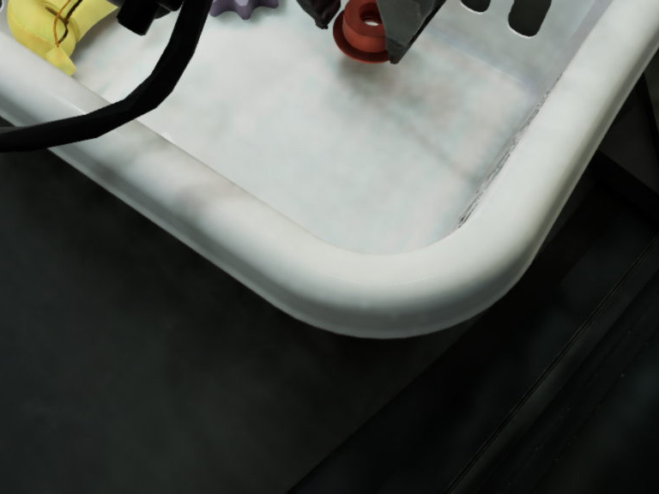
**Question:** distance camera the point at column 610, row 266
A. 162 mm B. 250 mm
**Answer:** B

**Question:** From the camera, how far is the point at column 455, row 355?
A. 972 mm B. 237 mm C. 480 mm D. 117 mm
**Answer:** B

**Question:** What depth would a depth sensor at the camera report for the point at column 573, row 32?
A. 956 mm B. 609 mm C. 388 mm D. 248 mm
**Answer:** D

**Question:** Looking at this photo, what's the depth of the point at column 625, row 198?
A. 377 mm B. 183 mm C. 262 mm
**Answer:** C

